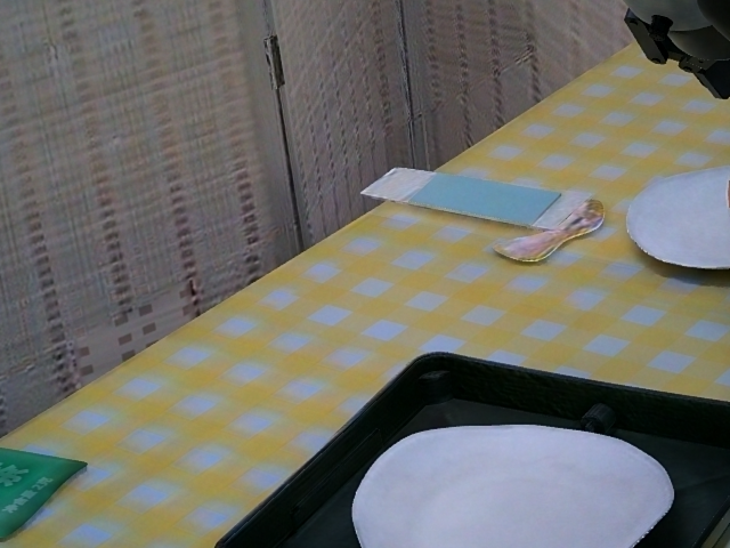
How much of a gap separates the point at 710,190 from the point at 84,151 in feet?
1.748

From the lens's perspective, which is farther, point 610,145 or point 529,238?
point 610,145

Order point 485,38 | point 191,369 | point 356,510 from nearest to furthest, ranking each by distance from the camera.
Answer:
point 356,510 → point 191,369 → point 485,38

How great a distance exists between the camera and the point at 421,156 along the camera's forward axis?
2.220 metres

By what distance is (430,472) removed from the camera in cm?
122.4

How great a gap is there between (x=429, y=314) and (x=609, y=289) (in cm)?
14.3

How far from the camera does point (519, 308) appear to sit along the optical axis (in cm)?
145.6

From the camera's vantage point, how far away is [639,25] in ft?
3.443

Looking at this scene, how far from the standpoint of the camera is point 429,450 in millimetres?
1233

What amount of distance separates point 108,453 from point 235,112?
1.445 ft

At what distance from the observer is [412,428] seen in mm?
1303

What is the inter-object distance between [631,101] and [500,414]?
0.600 m

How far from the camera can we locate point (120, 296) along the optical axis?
1.661 m

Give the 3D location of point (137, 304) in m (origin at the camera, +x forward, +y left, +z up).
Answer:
(1.672, 0.203, -0.027)

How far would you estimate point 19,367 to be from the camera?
162.9 centimetres

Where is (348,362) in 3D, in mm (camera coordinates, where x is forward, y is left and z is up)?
(1409, 12, -66)

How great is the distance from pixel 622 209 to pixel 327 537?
523mm

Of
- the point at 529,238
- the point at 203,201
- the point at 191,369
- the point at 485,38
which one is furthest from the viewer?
the point at 485,38

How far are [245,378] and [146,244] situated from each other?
294mm

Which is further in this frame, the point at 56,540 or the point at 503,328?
the point at 503,328

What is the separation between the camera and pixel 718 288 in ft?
4.751

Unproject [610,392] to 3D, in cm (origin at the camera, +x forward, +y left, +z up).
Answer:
(126.0, -16.5, -7.9)
